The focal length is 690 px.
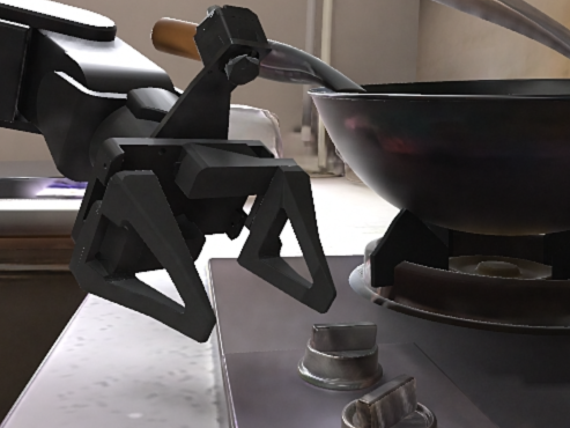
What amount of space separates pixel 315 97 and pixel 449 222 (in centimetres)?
13.6

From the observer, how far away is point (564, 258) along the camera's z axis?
19.09 inches

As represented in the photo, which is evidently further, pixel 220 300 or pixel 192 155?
pixel 220 300

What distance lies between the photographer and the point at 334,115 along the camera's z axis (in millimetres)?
486

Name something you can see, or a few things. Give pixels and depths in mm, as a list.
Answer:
- stove knob [328, 366]: 344 mm

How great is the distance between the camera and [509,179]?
41.5cm

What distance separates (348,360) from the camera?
0.341 meters

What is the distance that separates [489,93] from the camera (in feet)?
2.238

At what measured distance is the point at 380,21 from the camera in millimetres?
1576

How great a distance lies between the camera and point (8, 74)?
42.9 centimetres

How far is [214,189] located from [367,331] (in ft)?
0.355

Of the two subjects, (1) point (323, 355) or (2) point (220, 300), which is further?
(2) point (220, 300)

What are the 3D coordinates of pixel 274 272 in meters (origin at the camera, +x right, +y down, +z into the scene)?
(-0.005, 0.032, 0.385)

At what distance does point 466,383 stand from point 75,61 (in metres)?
0.278

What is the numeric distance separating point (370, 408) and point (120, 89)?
0.239m

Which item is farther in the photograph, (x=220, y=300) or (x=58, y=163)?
(x=220, y=300)

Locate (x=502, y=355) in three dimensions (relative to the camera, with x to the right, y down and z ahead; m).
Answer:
(0.126, 0.082, 0.395)

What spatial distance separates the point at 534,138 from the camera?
39.2cm
